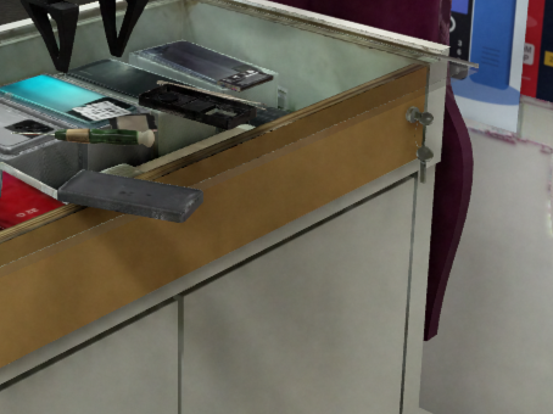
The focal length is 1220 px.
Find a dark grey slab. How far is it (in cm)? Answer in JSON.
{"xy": [137, 197], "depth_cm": 98.3}
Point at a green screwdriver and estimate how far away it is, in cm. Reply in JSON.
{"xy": [85, 136], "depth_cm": 110.5}
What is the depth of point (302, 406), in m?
1.350
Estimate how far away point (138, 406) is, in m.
1.136
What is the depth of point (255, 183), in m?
1.182
